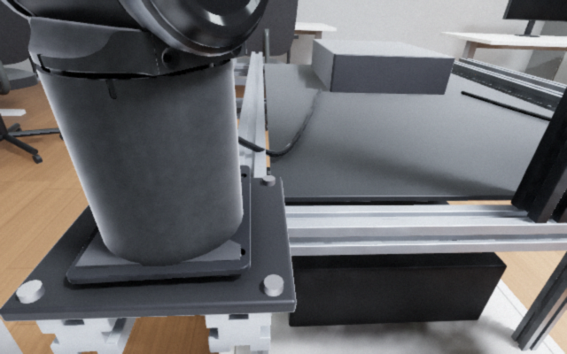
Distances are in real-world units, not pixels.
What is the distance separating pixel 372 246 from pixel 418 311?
18.22 inches

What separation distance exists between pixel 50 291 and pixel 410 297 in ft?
1.98

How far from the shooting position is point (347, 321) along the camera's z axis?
0.62 meters

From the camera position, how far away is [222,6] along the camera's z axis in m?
0.09

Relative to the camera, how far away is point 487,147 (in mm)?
380

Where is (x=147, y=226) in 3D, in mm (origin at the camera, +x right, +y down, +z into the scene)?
(-55, 20, 125)

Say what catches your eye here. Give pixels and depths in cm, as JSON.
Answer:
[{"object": "wire", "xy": [468, 94], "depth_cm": 59.8}]

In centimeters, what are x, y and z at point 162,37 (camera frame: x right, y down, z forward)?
(-3.4, -3.9, 8.6)

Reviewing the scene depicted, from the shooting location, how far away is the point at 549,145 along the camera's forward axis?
24.2 centimetres

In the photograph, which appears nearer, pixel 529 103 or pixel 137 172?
pixel 137 172

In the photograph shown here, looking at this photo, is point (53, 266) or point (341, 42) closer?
point (53, 266)

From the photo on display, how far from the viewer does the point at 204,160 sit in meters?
0.12

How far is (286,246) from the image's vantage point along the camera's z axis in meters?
0.17

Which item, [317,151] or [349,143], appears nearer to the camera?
[317,151]

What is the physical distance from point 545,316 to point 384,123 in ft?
1.52

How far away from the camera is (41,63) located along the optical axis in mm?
98

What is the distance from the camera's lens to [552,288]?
535 millimetres

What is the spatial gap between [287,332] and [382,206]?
44.7 cm
